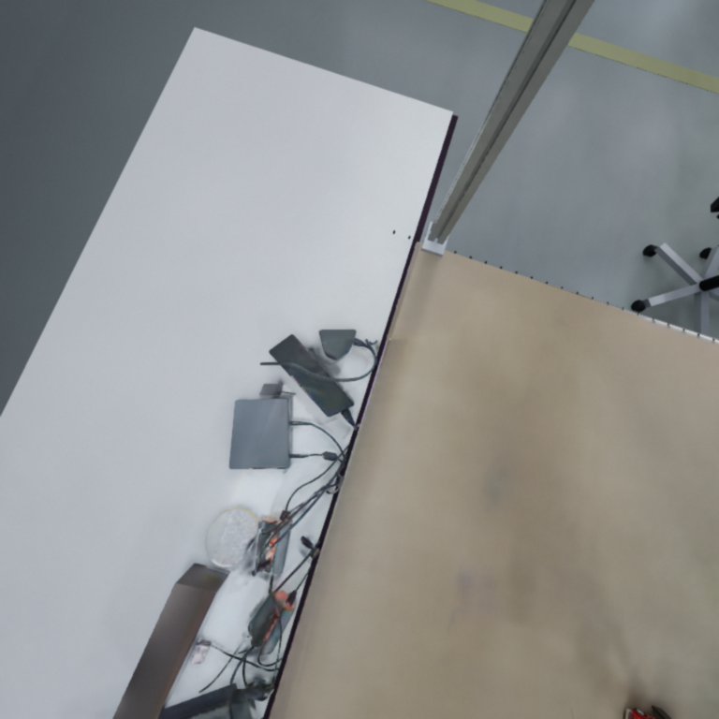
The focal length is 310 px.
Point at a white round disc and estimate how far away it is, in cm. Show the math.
Location: (226, 535)
Endpoints: (211, 523), (249, 549)
Size in the image = √((249 − 211)² + (549 − 523)²) = 46 px
True size ≈ 9.5 cm
Distance = focal length × true size ÷ size in the image = 310 × 9.5 ÷ 46 = 64.0 cm
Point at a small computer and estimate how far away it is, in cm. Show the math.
Location: (266, 443)
Endpoints: (260, 398), (260, 469)
Size in the image = 469 − 398 = 71 px
True size ≈ 14.8 cm
Distance = focal length × true size ÷ size in the image = 310 × 14.8 ÷ 71 = 64.6 cm
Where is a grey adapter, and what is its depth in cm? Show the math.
Location: (344, 340)
Endpoints: (337, 329), (337, 360)
Size in the image = 360 − 329 = 31 px
True size ≈ 7.1 cm
Distance = focal length × true size ÷ size in the image = 310 × 7.1 ÷ 31 = 71.0 cm
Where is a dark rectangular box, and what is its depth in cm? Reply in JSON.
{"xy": [145, 702], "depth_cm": 53.8}
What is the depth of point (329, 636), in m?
0.624
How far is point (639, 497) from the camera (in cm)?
69.6
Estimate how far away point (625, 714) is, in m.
0.624
